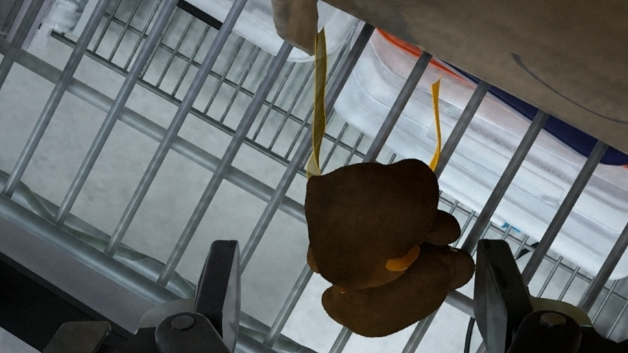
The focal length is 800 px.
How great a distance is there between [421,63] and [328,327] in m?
0.784

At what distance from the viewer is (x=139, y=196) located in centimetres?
25.9

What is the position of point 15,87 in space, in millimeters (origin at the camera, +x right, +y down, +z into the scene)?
(-385, -115, 1032)

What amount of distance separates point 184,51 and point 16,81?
226mm

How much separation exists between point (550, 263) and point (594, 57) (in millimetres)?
870

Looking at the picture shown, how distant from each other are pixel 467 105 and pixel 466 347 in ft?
2.538

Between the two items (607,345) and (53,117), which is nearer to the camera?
(607,345)

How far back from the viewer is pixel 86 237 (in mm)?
268

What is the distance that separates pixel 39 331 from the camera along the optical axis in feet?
3.074

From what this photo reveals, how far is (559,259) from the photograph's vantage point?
821 mm

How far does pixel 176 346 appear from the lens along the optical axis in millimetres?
159

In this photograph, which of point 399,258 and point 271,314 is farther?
point 271,314

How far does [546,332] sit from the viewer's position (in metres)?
0.162

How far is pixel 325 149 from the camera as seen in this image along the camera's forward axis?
988 mm

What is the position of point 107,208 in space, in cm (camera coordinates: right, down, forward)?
(-26.5, 4.0, 102.4)

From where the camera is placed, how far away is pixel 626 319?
37.56 inches

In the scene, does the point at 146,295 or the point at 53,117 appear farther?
the point at 53,117
